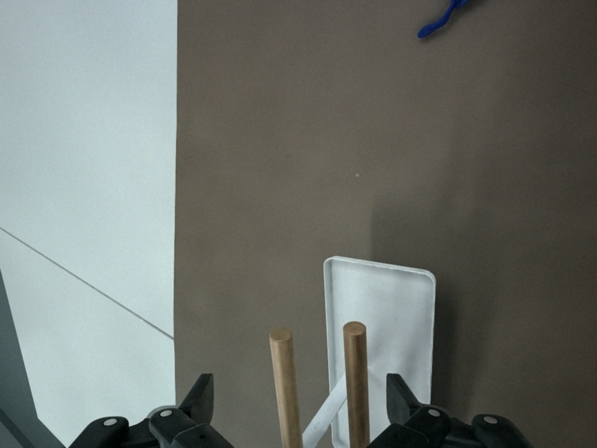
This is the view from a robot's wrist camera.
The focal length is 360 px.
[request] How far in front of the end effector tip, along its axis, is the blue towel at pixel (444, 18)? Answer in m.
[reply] It's 0.099 m.
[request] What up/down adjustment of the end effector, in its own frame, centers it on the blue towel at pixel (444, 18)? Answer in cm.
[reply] Move the gripper 25.6 cm up.
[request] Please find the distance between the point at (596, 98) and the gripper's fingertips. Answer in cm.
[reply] Distance is 29.5 cm.
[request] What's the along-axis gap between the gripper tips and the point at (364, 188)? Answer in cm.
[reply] Still 19.0 cm.
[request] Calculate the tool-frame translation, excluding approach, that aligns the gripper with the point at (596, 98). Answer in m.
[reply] Shift 0.221 m to the right and 0.180 m up.
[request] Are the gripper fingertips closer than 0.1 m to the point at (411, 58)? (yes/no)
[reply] No.
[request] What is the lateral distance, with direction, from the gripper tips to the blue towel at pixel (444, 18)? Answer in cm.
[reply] Best guess: 11.9 cm to the right.
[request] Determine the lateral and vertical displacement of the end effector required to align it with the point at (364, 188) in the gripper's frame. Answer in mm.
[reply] Aligning the claw with the point at (364, 188) in the gripper's own frame takes 69 mm to the right and 125 mm up.
